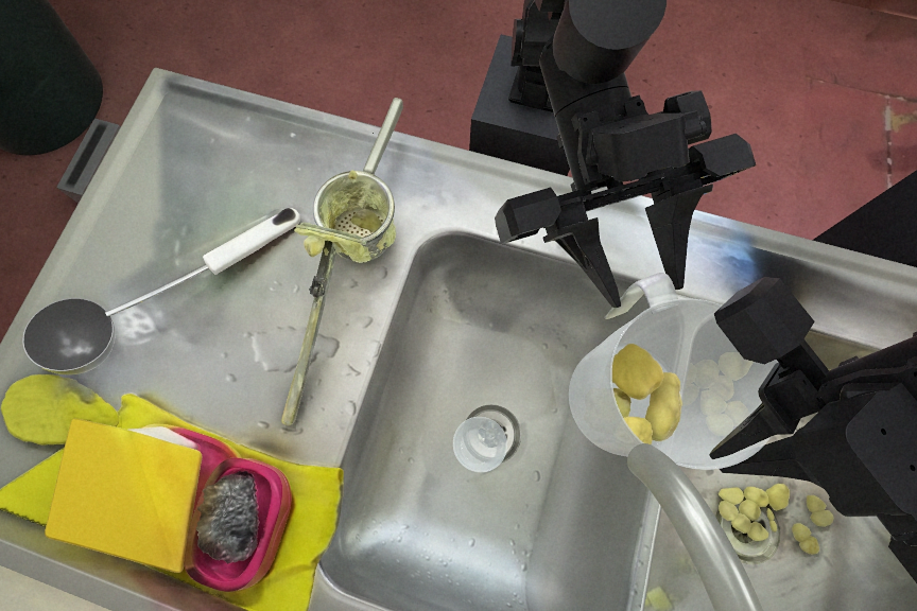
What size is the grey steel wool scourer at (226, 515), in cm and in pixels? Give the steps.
True span ≈ 7.9 cm
Edge pixels: (224, 476), (230, 563)
Span in pixels = √((230 - 224)² + (563 - 476)²) = 87 px
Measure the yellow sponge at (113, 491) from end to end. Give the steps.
True span ≈ 12.7 cm
Edge pixels: (57, 477), (193, 511)
Span in pixels = √((193 - 57)² + (511 - 477)²) = 140 px
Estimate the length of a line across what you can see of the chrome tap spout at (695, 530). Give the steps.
True span ≈ 1.6 cm
Edge pixels: (680, 539), (716, 518)
Span in pixels = √((716 - 680)² + (539 - 518)²) = 42 px
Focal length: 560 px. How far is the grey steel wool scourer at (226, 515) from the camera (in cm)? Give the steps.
Distance from the camera = focal length × true span / span in pixels = 560 × 7.9 / 87 = 50.9 cm
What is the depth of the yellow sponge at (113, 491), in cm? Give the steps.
Distance from the camera = focal length × true span / span in pixels = 560 × 12.7 / 140 = 50.8 cm
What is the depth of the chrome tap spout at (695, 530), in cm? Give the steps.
Distance from the camera = focal length × true span / span in pixels = 560 × 1.6 / 42 = 21.3 cm
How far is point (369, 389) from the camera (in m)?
0.622
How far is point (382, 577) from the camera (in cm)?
64.9
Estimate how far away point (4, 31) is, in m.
1.492
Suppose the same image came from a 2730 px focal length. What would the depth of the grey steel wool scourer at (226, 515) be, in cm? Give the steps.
Distance from the camera = focal length × true span / span in pixels = 2730 × 7.9 / 87 = 247.9 cm
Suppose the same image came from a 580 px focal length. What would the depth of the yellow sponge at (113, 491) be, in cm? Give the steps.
Distance from the camera = focal length × true span / span in pixels = 580 × 12.7 / 140 = 52.6 cm
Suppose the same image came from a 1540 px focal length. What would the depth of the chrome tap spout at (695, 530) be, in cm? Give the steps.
Distance from the camera = focal length × true span / span in pixels = 1540 × 1.6 / 42 = 58.7 cm
